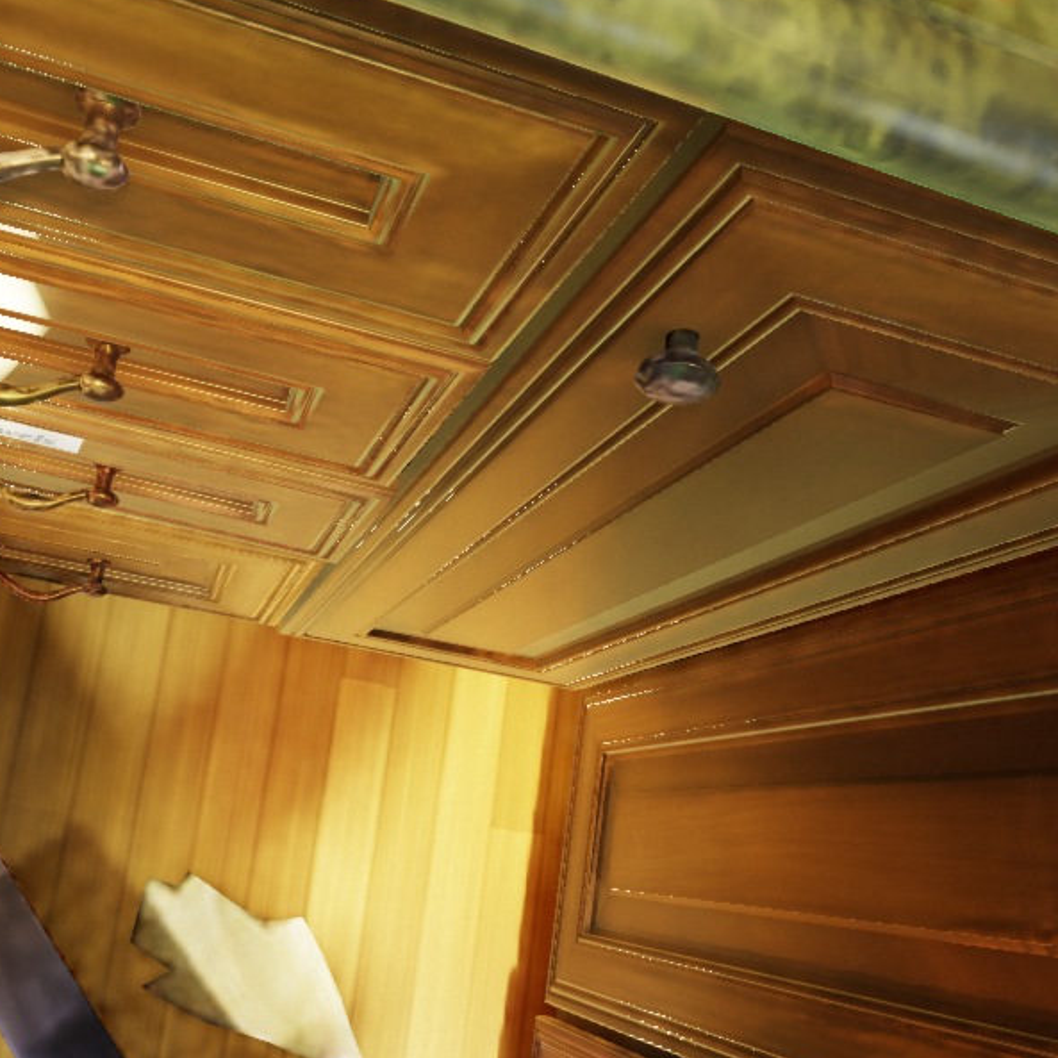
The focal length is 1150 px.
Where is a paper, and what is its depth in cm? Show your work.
Location: (256, 971)
Endpoints: (135, 922), (344, 1006)
Apparent size = sqrt((344 - 135)^2 + (1006 - 922)^2) = 225 px
Actual size: about 20.9 cm
Distance = focal length * actual size / apparent size = 1150 * 20.9 / 225 = 106.8 cm
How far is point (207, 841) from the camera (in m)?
1.068
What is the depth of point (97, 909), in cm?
103.5
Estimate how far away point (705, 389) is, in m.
0.370
